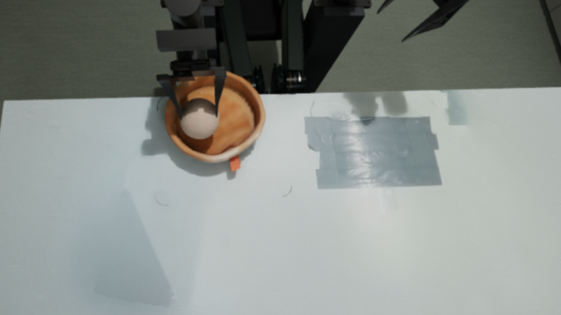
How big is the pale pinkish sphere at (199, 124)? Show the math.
Real size ≈ 8.5 cm
Edges: (199, 98), (199, 139)
Apparent size = 139 - 98 = 41 px
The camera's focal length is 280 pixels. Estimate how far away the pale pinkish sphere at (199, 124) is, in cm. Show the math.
Depth = focal length · real size / apparent size = 280 · 8.5 / 41 = 58.0 cm
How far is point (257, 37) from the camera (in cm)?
118.1
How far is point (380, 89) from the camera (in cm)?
164.1
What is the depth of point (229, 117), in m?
0.679
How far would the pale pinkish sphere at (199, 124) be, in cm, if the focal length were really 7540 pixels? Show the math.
Depth = focal length · real size / apparent size = 7540 · 8.5 / 41 = 1563.2 cm
